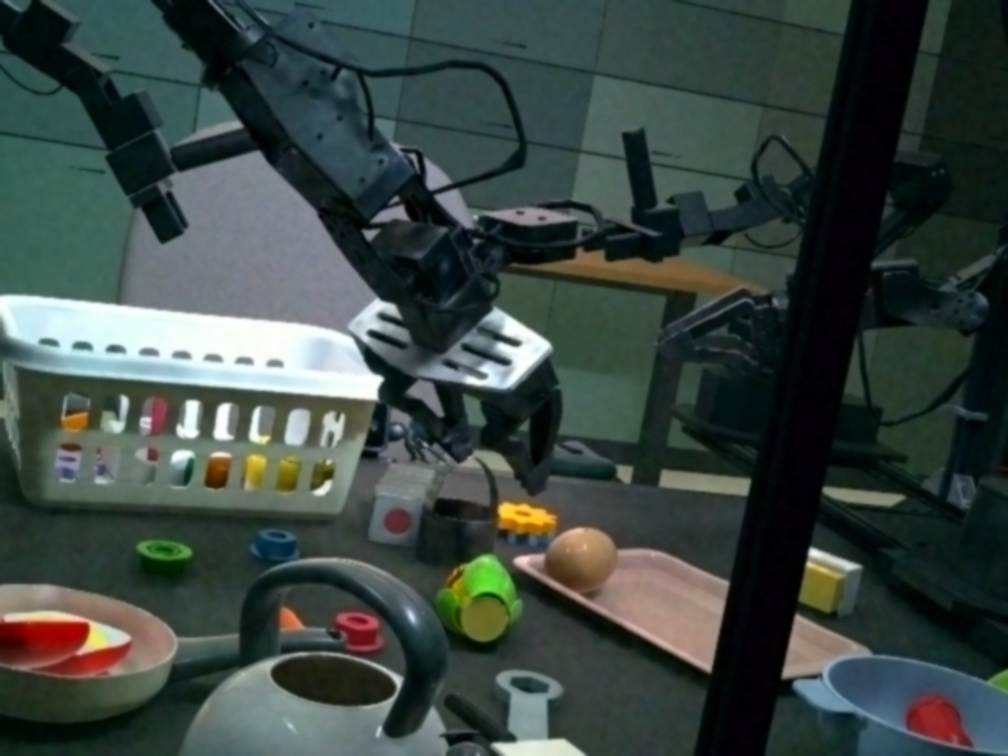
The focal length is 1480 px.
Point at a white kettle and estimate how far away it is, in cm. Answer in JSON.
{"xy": [265, 720], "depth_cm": 59.2}
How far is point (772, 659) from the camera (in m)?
0.56
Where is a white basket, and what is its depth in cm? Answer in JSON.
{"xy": [43, 377], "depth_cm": 96.4}
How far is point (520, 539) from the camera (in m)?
1.11
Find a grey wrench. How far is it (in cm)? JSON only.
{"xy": [526, 722], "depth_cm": 77.1}
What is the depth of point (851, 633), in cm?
104.0
